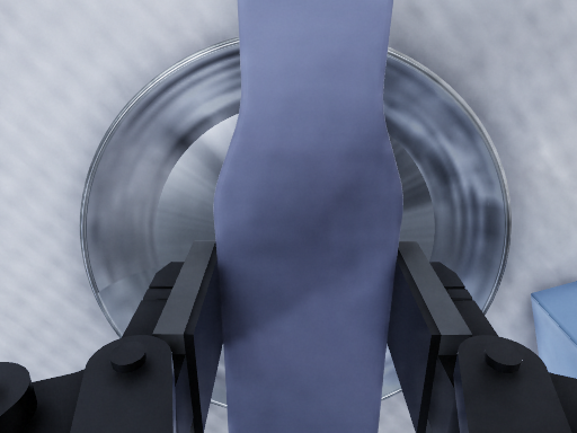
the surface at (502, 341) ↔ the surface at (34, 12) distance - 14.3 centimetres
the surface at (180, 166) depth from viewpoint - 14.7 centimetres
depth to the surface at (165, 118) - 13.7 centimetres
point-to-point distance the surface at (165, 118)–the surface at (180, 166) - 1.6 centimetres
the surface at (312, 415)–the surface at (120, 328) distance - 8.0 centimetres
